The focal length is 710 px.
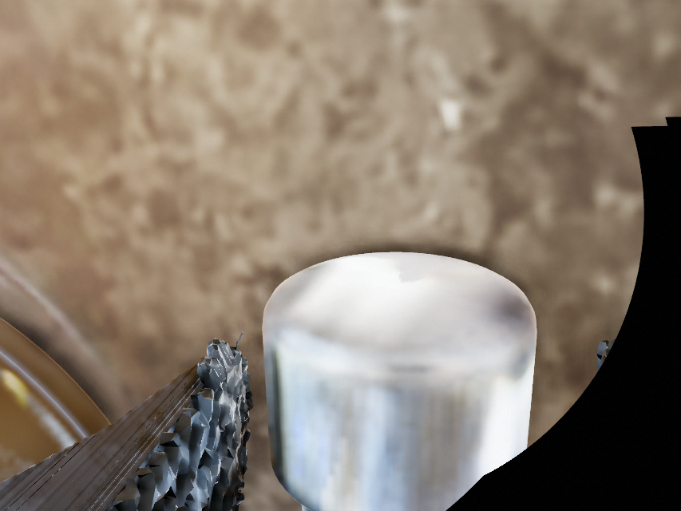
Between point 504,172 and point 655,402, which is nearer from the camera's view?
point 655,402

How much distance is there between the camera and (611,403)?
0.02 meters

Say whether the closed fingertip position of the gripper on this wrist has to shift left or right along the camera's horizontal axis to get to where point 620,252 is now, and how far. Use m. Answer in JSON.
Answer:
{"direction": "right", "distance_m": 0.030}

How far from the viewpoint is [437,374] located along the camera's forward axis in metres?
0.08

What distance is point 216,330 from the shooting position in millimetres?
124

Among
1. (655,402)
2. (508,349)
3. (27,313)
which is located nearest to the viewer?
(655,402)

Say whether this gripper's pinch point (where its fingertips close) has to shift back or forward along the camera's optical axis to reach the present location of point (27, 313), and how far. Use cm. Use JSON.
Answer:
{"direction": "forward", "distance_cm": 2.2}

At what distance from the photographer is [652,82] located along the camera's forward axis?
0.315ft

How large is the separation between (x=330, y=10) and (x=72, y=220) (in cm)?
5.8

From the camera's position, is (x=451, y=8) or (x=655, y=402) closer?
(x=655, y=402)

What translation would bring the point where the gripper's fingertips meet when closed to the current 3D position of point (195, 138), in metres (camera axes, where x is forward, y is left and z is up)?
(0.002, 0.035, 0.038)

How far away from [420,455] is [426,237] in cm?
3.9

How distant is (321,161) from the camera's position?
0.360 feet

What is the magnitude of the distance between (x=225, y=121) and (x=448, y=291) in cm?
4.5

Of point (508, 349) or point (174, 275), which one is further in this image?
point (174, 275)

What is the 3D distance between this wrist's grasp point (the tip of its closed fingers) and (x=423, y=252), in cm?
2.0

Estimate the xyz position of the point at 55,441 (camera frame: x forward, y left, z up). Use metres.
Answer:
(0.119, 0.048, -0.031)

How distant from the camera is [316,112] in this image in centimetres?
10.7

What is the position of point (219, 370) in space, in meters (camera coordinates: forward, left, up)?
(0.092, 0.016, -0.015)

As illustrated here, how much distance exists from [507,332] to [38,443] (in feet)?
0.26

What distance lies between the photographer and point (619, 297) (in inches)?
4.22

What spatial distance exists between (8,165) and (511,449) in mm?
94

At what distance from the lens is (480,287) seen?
9.5 centimetres

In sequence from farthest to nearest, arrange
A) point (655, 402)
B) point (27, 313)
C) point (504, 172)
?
point (27, 313), point (504, 172), point (655, 402)

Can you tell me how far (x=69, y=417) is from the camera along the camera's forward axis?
0.12 m

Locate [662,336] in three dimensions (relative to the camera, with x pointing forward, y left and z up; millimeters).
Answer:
(16, -7, -2)
